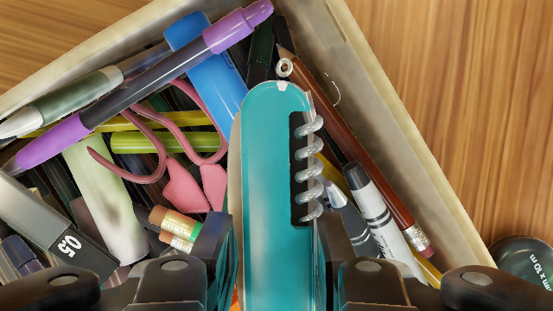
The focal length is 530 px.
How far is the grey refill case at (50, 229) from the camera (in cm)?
22.3
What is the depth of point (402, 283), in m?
0.092
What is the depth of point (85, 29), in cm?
27.0
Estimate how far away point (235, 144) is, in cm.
13.8
